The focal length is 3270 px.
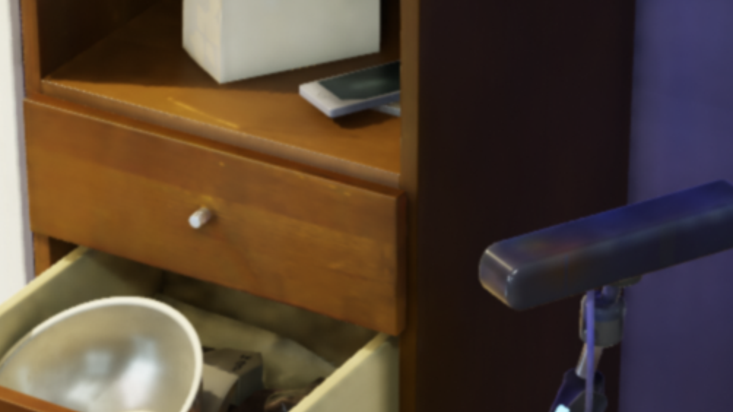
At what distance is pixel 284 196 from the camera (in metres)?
2.558

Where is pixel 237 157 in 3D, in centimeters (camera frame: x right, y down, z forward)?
(-10.1, -3.8, 256.5)

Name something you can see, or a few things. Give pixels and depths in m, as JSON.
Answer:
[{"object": "white phone", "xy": [340, 95], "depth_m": 2.597}]

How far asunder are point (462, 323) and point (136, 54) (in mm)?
351

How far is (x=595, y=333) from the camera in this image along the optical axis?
185.9 cm

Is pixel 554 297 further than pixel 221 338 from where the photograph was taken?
No

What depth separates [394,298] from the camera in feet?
8.349

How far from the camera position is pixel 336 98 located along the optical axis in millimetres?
2592

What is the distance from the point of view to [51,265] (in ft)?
9.000

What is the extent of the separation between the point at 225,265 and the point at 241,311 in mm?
205

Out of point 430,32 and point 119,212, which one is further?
point 119,212

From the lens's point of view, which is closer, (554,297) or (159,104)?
(554,297)

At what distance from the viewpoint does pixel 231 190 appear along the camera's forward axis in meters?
2.583

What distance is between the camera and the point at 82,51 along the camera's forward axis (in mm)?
2705

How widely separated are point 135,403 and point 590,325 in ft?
2.935

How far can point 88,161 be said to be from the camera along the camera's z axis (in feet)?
8.685

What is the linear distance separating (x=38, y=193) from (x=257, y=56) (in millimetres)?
216

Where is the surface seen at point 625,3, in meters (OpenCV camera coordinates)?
(0.220, -0.172, 2.780)
